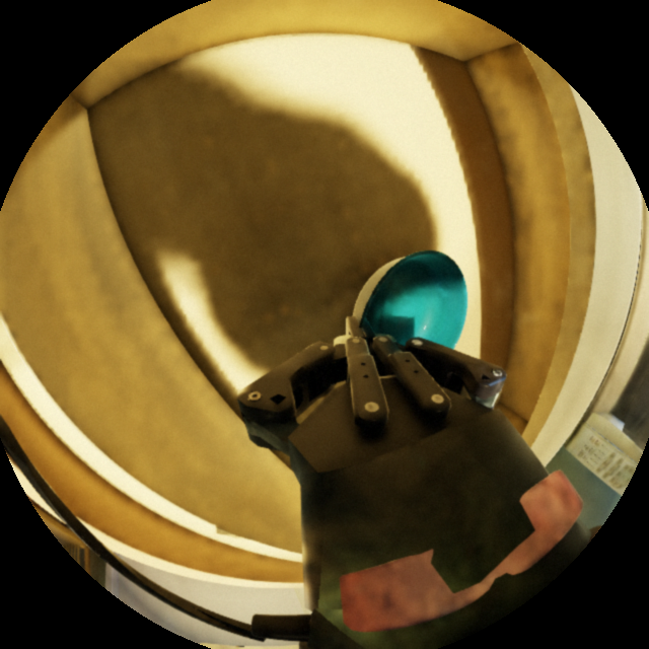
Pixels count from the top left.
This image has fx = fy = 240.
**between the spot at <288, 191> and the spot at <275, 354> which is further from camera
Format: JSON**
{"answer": "spot at <275, 354>"}

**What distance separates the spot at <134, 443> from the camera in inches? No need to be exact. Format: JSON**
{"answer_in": 3}

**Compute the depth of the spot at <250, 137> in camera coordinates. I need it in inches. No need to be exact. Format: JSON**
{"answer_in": 5}

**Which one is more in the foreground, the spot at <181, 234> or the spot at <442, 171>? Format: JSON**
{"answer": "spot at <181, 234>"}

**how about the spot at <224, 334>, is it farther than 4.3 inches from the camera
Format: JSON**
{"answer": true}

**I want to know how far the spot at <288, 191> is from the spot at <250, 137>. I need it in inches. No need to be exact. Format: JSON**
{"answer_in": 2}

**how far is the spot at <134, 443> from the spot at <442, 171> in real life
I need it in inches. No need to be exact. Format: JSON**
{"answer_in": 13}

